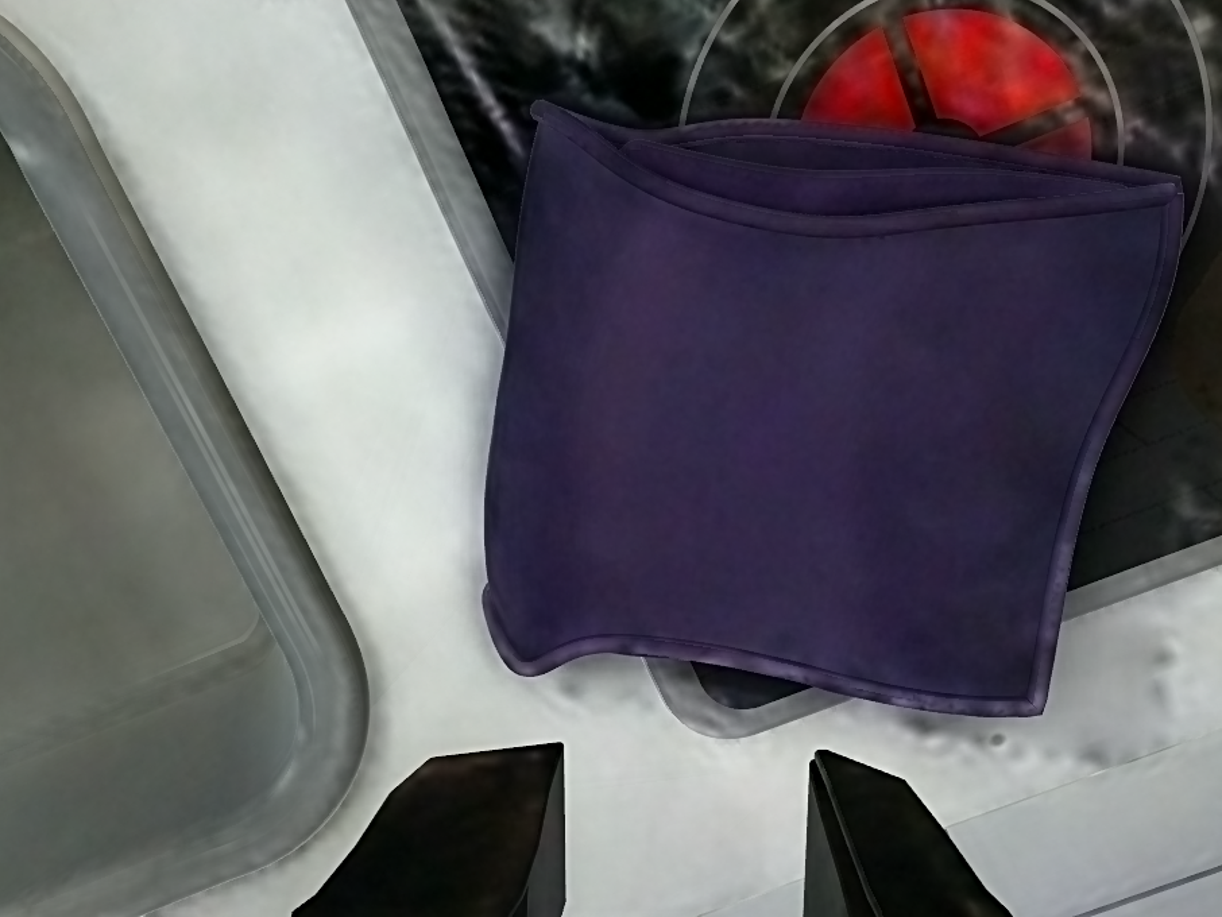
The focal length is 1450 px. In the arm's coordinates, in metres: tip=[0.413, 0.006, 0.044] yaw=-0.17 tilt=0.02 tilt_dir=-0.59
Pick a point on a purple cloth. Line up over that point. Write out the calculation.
Purple cloth: at (803, 320)
Where the gripper would land: (640, 528)
Offset right in the image ~ 0.026 m
Offset up in the image ~ 0.036 m
Image right, in the arm's axes = (cos(yaw), sin(yaw)) = (cos(-0.17), sin(-0.17)) = (0.986, -0.169)
Image up, in the arm's axes = (-sin(yaw), cos(yaw)) = (0.169, 0.986)
Move = offset right * image right + offset up * image up = 0.026 * (0.986, -0.169) + 0.036 * (0.169, 0.986) = (0.032, 0.031) m
Goal = tip + move = (0.413, 0.006) + (0.032, 0.031) = (0.445, 0.037) m
Distance to move = sqrt(0.032**2 + 0.031**2) = 0.045 m
Lined up before the move (within 0.02 m)? 0.045 >= 0.02, so no
